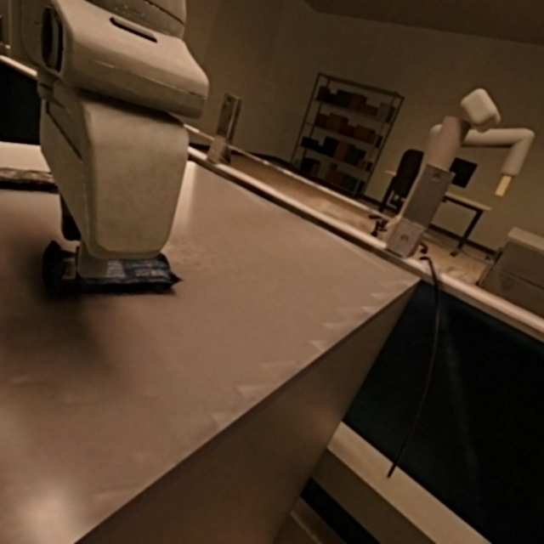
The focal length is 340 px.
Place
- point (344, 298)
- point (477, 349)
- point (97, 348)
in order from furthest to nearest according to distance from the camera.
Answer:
point (477, 349)
point (344, 298)
point (97, 348)

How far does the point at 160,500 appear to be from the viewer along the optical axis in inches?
7.14

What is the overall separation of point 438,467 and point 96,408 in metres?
0.764

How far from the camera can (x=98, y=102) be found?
0.491 ft

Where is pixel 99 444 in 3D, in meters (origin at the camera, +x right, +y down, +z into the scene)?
(-0.087, 0.087, 0.173)

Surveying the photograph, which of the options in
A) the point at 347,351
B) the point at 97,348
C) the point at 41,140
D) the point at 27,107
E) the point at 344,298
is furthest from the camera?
the point at 27,107

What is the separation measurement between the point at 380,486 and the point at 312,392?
20.50 inches

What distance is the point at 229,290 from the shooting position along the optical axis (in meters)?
0.348

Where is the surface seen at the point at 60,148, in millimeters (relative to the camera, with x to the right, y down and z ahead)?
(-136, -79, 219)

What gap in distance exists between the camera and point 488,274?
1.554 metres

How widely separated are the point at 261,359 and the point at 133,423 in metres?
0.107

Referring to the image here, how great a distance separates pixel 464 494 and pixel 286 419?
0.617m

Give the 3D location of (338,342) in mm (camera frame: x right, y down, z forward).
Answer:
(64, 67, 327)

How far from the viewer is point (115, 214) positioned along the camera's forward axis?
161mm

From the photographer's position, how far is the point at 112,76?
0.470 feet

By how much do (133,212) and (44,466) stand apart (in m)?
0.125

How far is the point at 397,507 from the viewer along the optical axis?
2.230ft

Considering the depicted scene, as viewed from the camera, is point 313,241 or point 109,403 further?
point 313,241

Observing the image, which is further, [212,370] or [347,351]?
[347,351]

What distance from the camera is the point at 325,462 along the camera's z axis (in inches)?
30.12

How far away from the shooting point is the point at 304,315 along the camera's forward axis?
0.348 m

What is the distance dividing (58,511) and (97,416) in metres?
0.048
